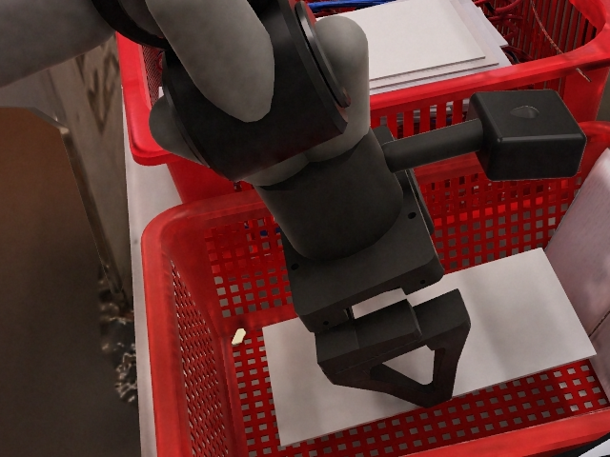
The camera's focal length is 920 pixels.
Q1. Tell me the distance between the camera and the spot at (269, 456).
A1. 50.4 centimetres

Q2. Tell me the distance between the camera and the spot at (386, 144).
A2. 40.3 centimetres

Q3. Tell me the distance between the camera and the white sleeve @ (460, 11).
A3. 58.3 centimetres

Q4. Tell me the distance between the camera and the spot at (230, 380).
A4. 54.7 centimetres

